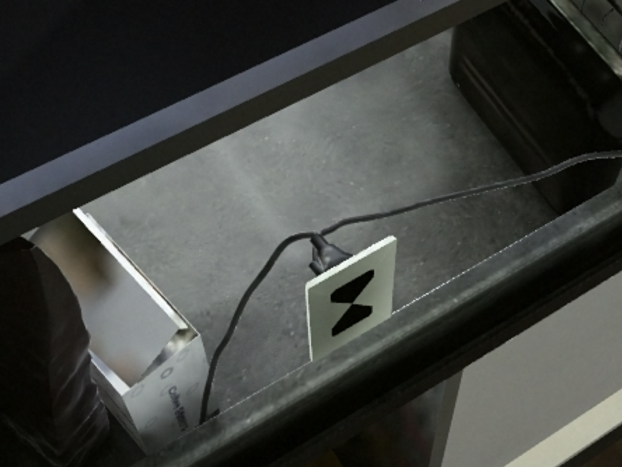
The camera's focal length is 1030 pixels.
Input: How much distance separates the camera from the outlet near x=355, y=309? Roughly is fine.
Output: around 71 cm
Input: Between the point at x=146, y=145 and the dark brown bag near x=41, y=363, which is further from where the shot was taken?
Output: the dark brown bag near x=41, y=363
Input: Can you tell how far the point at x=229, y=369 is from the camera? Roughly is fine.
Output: around 91 cm
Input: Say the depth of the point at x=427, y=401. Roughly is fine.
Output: around 102 cm
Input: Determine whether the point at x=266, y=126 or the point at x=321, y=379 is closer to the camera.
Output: the point at x=321, y=379
